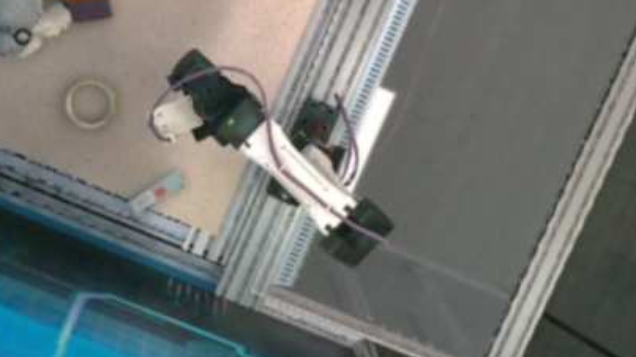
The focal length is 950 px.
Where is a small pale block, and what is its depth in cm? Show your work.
Position in the image: (145, 201)
Opposite edges: (131, 208), (181, 175)
Apparent size = sqrt((181 - 131)^2 + (208 - 175)^2) = 60 px
Actual size ≈ 11.2 cm
Depth = focal length * actual size / apparent size = 950 * 11.2 / 60 = 177.3 cm
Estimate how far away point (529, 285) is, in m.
1.818
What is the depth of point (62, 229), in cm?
179.6
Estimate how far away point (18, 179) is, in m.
1.779
